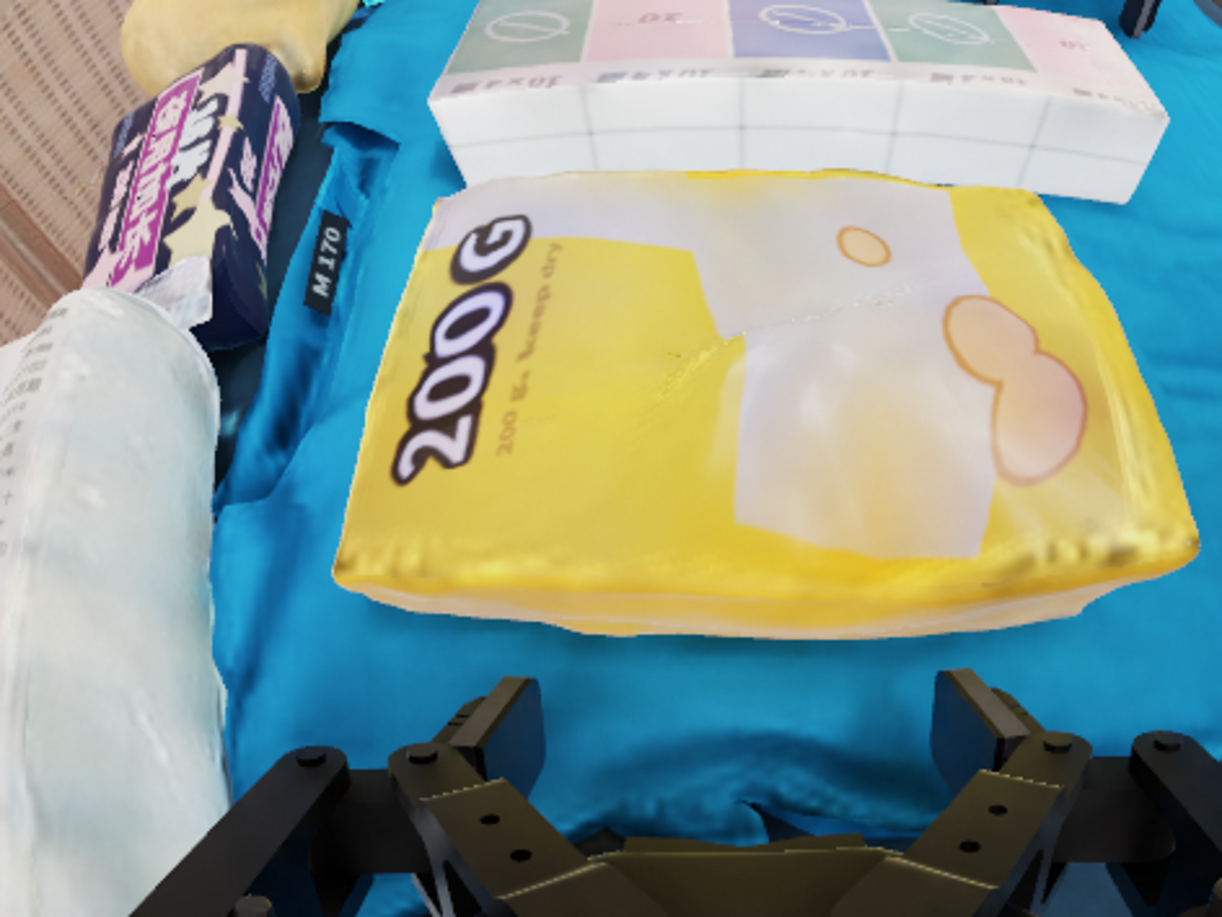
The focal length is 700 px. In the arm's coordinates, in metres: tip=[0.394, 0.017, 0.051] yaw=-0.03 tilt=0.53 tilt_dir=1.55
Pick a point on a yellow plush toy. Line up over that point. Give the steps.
Yellow plush toy: pixel (182, 24)
Going straight down, the gripper lands at: (737, 715)
Offset right in the picture ≈ -0.248 m
Offset up in the picture ≈ 0.258 m
Picture right, in the arm's axes = (cos(yaw), sin(yaw)) = (cos(-0.03), sin(-0.03)) = (1.000, -0.030)
Picture up, in the arm's axes = (-sin(yaw), cos(yaw)) = (0.030, 1.000)
Move = offset right * picture right + offset up * picture up = -0.248 * (1.000, -0.030) + 0.258 * (0.030, 1.000) = (-0.240, 0.265) m
Goal = tip + move = (0.394, 0.017) + (-0.240, 0.265) = (0.154, 0.282) m
Distance to move = sqrt((-0.240)^2 + 0.265^2) = 0.358 m
Lined up before moving (within 0.02 m)? 0.358 >= 0.02, so no
